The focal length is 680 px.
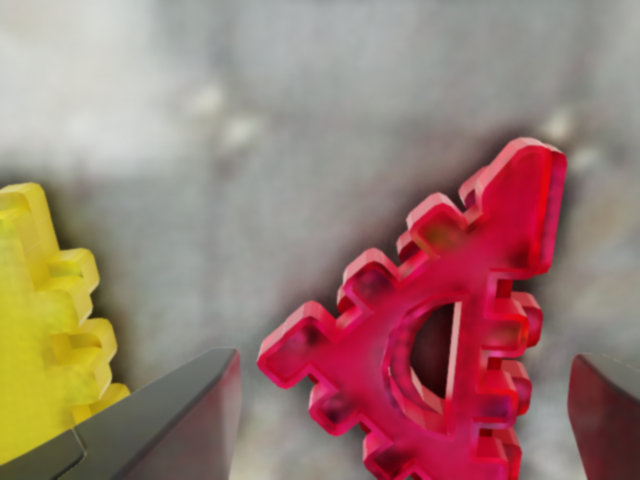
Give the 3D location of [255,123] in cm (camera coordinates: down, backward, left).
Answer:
(-1.9, -11.4, 1.1)

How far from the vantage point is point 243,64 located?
111 millimetres

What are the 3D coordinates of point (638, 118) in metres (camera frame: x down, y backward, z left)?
(-0.020, -0.111, -0.052)

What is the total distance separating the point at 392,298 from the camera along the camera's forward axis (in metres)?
0.111

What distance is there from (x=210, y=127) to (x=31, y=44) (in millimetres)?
32

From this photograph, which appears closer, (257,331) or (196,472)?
(196,472)

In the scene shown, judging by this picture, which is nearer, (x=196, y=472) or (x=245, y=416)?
(x=196, y=472)

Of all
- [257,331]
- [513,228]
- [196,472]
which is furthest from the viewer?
[257,331]

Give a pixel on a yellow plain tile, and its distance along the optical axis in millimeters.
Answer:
[31,195], 115 millimeters

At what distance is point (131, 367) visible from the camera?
13.1cm

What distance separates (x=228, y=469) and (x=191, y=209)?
4.5 cm

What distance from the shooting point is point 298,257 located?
0.399 ft

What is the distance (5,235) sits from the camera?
4.30 inches

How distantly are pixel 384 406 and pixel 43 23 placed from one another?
0.085 meters

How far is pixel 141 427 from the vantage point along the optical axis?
0.075 metres

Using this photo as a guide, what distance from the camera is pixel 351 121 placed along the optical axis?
0.113 meters

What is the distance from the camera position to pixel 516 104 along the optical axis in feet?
0.365
